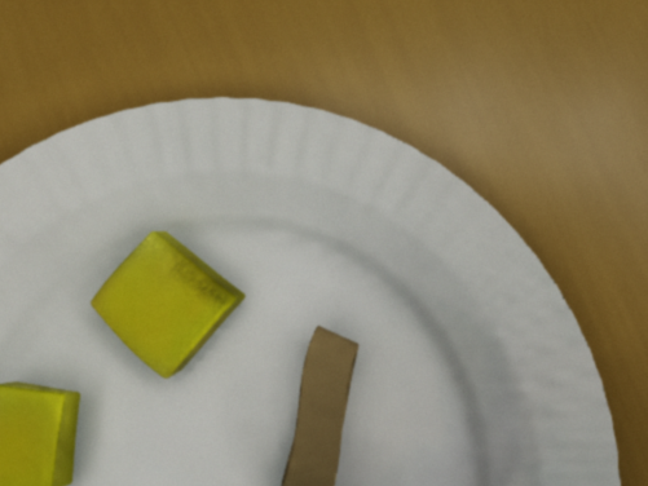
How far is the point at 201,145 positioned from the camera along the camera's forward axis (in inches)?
7.68

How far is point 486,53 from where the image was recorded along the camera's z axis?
0.219 meters

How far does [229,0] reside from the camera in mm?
219

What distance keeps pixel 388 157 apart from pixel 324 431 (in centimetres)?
8.1

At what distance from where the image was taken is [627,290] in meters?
0.208

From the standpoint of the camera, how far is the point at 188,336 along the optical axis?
18.8 cm

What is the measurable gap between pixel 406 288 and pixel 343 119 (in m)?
0.055

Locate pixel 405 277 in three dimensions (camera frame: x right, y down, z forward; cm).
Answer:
(2.5, 1.1, 19.9)

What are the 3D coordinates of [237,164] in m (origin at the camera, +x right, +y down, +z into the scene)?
(-0.026, -0.024, 0.196)

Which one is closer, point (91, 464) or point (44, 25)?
point (91, 464)

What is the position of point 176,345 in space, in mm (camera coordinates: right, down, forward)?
(-43, 30, 188)

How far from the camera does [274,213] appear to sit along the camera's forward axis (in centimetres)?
20.2

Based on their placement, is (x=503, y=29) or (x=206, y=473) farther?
(x=503, y=29)

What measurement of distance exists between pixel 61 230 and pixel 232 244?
0.169 feet

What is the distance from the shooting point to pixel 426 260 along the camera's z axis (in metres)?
0.195

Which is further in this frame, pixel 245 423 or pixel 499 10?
pixel 499 10

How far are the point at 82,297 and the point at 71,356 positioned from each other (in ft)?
0.060

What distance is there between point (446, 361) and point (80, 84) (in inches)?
5.87

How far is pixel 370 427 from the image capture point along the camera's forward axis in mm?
199

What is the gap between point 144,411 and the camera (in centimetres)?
19.9

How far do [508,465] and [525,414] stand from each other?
1.7cm
